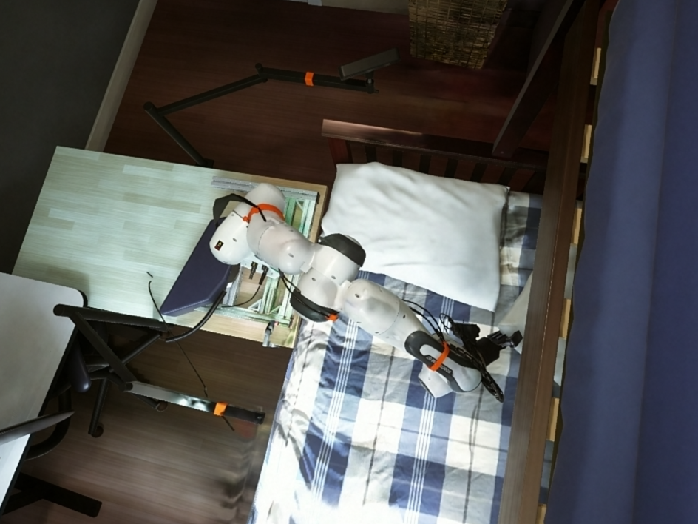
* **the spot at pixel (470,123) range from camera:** 7.5 ft
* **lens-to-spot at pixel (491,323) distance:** 4.5 ft
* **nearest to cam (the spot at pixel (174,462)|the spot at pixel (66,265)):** the spot at pixel (66,265)
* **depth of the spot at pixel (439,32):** 7.1 ft
